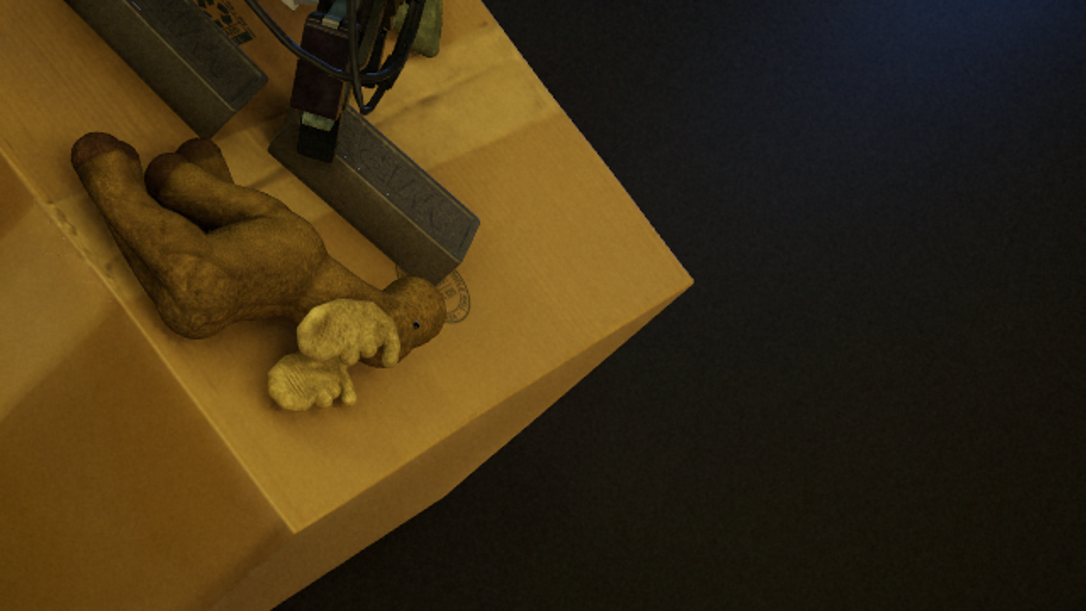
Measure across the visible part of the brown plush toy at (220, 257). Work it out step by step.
True span ≈ 20.2 cm
Endpoints: (71, 161), (391, 368)
Span in the image = √((391 - 71)² + (368 - 161)²) = 381 px
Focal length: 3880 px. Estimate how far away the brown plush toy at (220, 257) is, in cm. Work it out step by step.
Depth = focal length × true span / span in the image = 3880 × 20.2 / 381 = 205.7 cm
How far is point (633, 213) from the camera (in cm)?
240.3
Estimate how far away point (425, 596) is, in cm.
249.0
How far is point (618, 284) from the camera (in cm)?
234.8
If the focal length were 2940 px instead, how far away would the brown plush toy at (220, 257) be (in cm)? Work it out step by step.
Depth = focal length × true span / span in the image = 2940 × 20.2 / 381 = 155.9 cm
